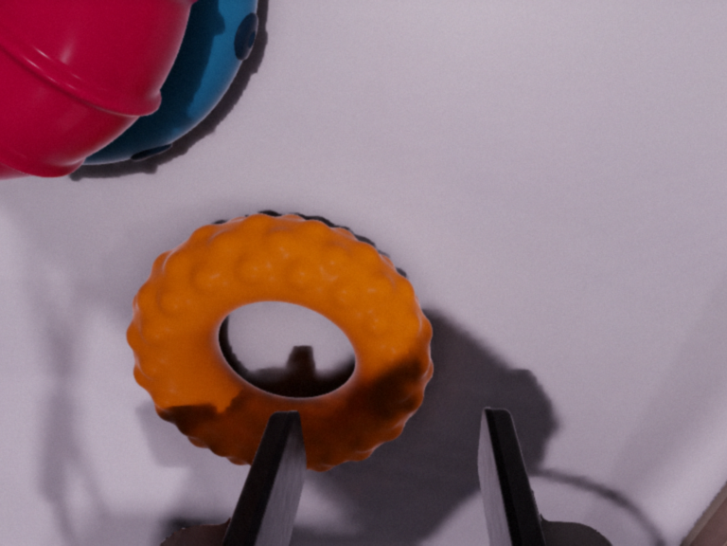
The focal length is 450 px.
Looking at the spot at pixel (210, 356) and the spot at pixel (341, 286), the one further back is the spot at pixel (210, 356).
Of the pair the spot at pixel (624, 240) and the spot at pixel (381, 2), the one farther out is the spot at pixel (624, 240).
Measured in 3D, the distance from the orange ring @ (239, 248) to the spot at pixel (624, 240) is 108 mm.
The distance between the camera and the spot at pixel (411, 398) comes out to 131 mm.
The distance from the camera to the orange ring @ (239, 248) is 114 mm.
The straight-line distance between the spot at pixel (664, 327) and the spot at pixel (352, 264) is 106 mm.
